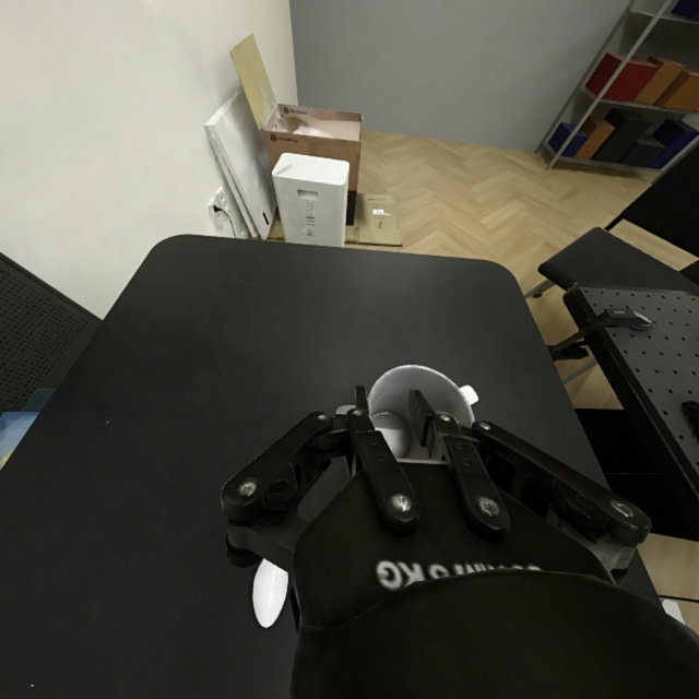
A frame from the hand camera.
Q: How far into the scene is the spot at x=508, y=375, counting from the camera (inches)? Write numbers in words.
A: Thirteen inches
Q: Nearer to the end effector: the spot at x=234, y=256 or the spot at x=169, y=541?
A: The spot at x=169, y=541
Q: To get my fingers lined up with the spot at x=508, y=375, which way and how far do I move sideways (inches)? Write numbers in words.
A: Right: eight inches
